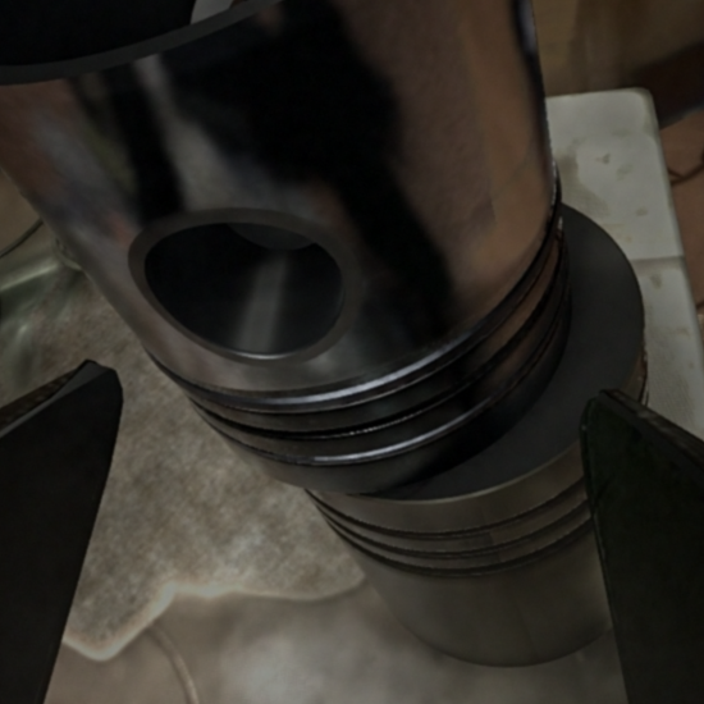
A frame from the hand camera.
A straight line from the dark grey piston ring at column 37, row 223 to the point at column 158, row 17 would be 14.5 inches long.
The scene depth at the dark grey piston ring at column 37, row 223 is 20.6 inches.
From the viewpoint of this photo, the point at column 476, row 659 is 10.7 inches away.
Straight-line distance, the point at column 476, row 659 to the point at column 140, row 145: 8.7 inches.
In camera coordinates, the point at column 213, row 607 has a depth of 12.6 inches.
The point at column 416, row 457 and the point at column 536, row 420 are 1.2 inches apart.
The point at column 416, row 457 sits 7.0 inches from the camera.
